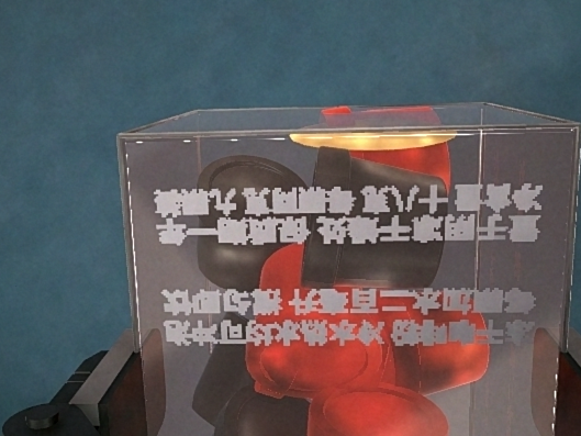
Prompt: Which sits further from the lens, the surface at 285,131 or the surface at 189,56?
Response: The surface at 189,56.

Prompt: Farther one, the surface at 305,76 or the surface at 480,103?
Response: The surface at 305,76.

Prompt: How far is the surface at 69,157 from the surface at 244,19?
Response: 10.4 cm.

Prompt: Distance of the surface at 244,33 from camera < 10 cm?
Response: Nope.

